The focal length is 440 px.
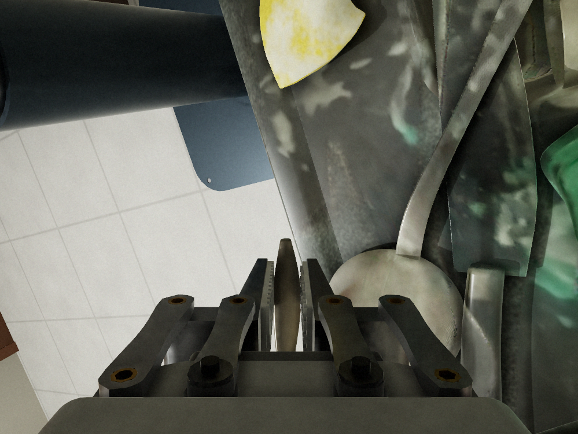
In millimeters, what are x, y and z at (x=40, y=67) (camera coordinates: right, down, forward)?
(-270, -163, 472)

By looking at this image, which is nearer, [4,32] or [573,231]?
[573,231]

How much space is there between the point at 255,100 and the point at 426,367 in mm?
205

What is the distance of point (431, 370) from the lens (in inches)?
4.07

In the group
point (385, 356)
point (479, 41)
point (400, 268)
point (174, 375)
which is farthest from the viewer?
point (400, 268)

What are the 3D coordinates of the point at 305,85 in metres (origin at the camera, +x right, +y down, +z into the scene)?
(0.010, -0.078, 0.257)

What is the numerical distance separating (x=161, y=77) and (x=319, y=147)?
1.467 feet

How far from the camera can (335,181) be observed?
26.7 centimetres

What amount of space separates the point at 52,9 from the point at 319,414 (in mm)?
571

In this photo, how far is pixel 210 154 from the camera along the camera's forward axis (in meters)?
1.076

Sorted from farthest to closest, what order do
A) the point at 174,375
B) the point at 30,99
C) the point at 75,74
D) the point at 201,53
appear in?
the point at 201,53 > the point at 75,74 > the point at 30,99 > the point at 174,375

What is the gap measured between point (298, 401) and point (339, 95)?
0.197 meters

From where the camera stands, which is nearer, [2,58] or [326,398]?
[326,398]

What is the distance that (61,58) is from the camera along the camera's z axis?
19.36 inches

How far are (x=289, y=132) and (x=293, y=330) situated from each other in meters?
0.121

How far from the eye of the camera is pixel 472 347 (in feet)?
0.784

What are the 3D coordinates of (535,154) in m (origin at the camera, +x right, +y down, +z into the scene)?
(0.119, -0.030, 0.211)

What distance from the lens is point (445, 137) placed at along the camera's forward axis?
216 millimetres

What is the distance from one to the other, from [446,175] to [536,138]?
1.74 inches

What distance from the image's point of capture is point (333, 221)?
277 mm

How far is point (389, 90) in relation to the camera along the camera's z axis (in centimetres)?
23.5

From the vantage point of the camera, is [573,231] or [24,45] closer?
[573,231]

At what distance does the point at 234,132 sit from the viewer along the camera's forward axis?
1.020 metres
